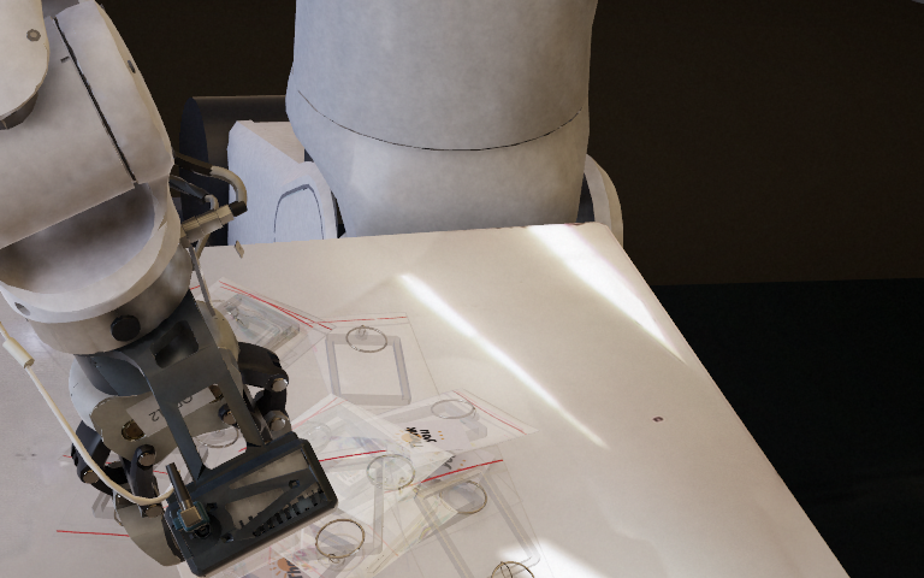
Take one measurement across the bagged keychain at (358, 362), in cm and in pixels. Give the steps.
True span ~ 6.4 cm
Opposite edges: (317, 366), (423, 357)
Span in pixels = sqrt((423 - 317)**2 + (366 - 357)**2) = 106 px
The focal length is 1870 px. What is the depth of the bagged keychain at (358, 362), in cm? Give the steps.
Depth = focal length * true span / span in pixels = 1870 * 6.4 / 106 = 112.9 cm
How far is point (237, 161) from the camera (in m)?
1.681
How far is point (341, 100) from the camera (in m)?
1.323
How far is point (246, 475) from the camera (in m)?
0.779
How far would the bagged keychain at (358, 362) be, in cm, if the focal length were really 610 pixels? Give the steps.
Depth = focal length * true span / span in pixels = 610 * 6.4 / 106 = 36.8 cm
